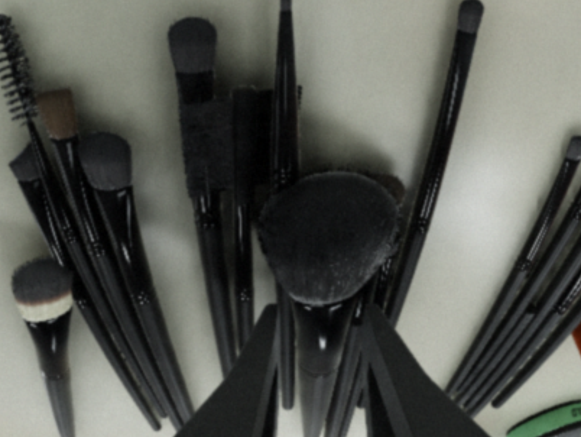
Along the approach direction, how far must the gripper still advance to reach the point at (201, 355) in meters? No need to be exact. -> 0.02 meters
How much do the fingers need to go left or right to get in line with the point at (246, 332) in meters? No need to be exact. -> 0.02 meters to the left
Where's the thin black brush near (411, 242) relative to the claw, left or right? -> right
